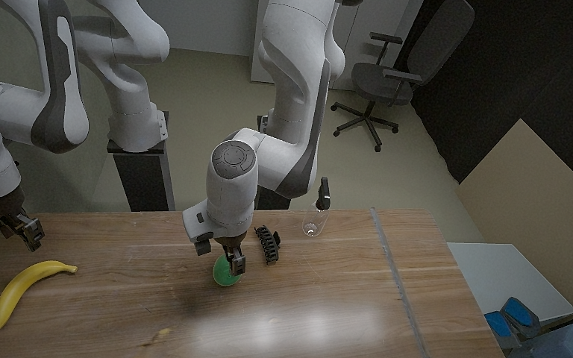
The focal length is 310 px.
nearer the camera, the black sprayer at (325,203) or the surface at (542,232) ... The black sprayer at (325,203).
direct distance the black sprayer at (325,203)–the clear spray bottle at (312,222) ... 9.2 centimeters.
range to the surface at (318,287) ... 83.2 centimeters.
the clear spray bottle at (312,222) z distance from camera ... 87.3 centimeters.
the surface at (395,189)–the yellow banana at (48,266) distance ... 214.7 centimeters.
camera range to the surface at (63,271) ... 74.8 centimeters.
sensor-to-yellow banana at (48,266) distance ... 72.1 centimeters.
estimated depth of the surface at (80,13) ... 168.0 centimeters.
